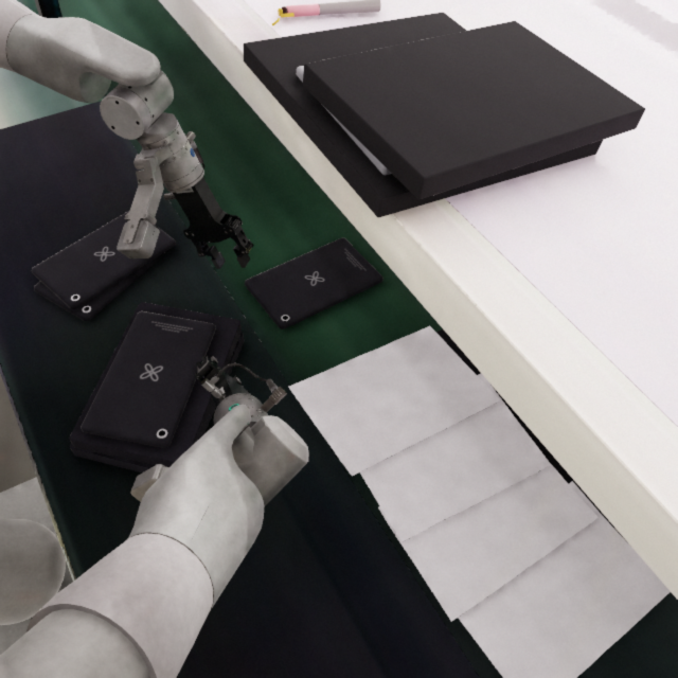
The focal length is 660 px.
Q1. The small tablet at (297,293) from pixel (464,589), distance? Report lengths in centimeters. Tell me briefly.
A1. ~54.0 cm

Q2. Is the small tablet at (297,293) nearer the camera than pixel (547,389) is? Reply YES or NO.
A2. NO

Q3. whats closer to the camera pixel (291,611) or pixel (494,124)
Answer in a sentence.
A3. Pixel (494,124) is closer to the camera.

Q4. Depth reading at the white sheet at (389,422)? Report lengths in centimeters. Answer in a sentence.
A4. Its depth is about 87.0 cm.

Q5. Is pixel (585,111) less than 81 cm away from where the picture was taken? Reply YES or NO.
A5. YES

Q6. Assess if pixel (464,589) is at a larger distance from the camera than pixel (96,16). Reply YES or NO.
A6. NO

